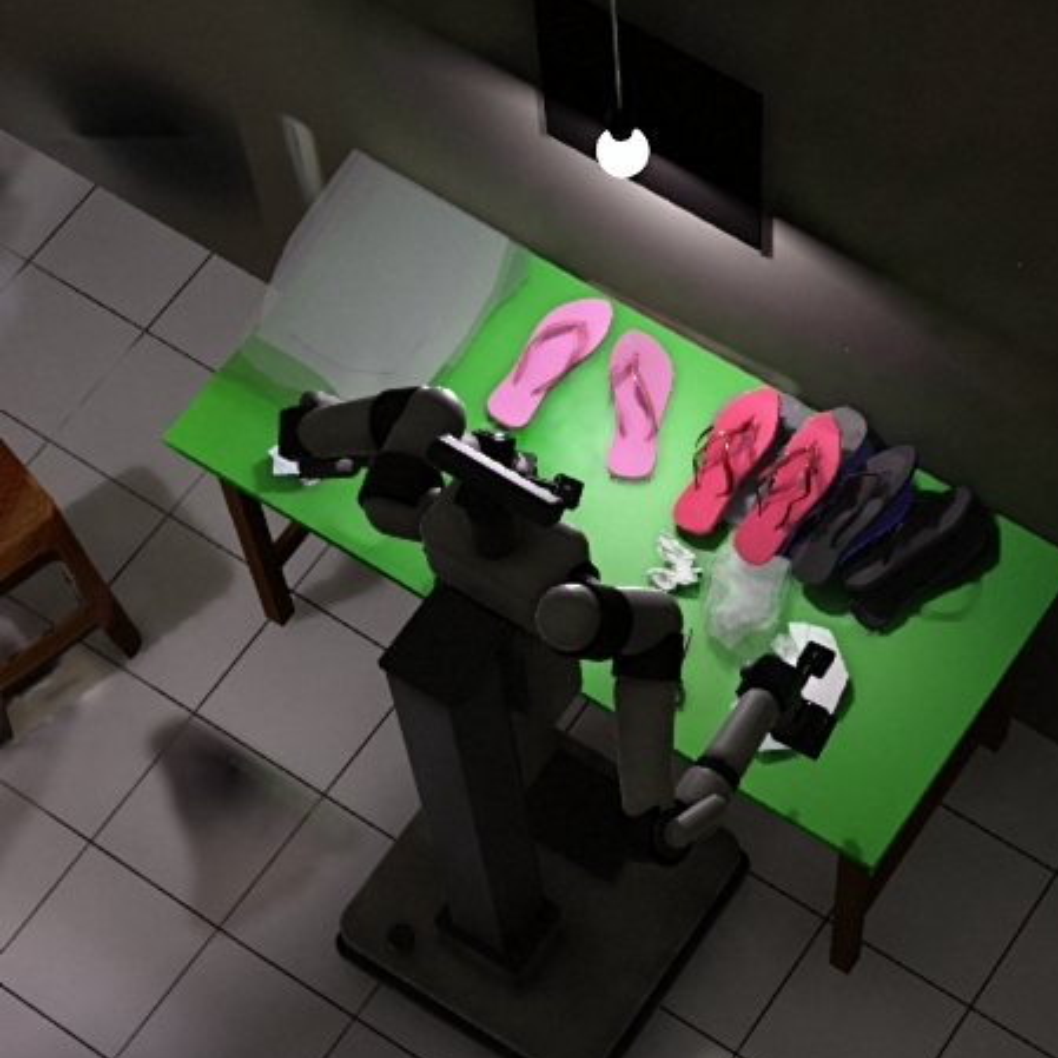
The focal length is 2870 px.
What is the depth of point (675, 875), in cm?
447.4
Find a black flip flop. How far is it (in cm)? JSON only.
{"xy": [877, 488], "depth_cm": 417.3}
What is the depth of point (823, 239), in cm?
389.0
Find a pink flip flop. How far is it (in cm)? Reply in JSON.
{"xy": [766, 536], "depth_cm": 417.4}
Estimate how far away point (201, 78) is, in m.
4.62
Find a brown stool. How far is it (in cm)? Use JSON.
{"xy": [38, 521], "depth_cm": 440.7}
